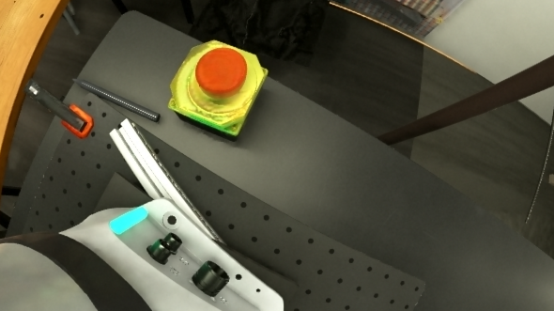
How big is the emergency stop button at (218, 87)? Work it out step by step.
True size ≈ 7.6 cm
Opposite edges: (178, 70), (255, 103)
Size in pixels = √((255 − 178)² + (103 − 70)²) = 84 px
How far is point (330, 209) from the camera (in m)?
0.292
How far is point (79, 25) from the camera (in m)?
1.254
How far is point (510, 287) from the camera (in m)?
0.289
